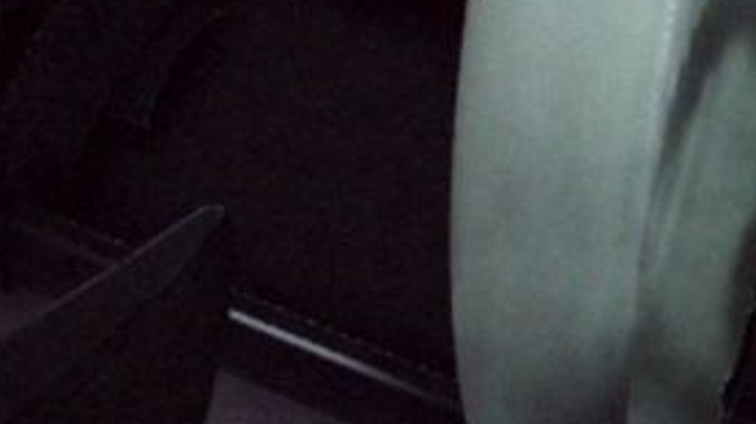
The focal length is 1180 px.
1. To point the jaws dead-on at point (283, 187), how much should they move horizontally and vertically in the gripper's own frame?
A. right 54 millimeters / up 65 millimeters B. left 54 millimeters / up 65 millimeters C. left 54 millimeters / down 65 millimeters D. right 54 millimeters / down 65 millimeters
C.
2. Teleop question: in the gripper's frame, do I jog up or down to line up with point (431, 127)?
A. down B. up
A.
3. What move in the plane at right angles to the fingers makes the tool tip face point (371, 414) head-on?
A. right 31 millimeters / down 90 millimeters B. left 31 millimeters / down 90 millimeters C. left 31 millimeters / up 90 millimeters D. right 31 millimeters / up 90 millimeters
B.
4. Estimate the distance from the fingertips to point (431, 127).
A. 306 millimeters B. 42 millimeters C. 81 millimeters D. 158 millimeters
D.
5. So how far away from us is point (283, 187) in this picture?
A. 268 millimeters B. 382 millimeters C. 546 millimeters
A.
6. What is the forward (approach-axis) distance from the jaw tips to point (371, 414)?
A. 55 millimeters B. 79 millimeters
B.
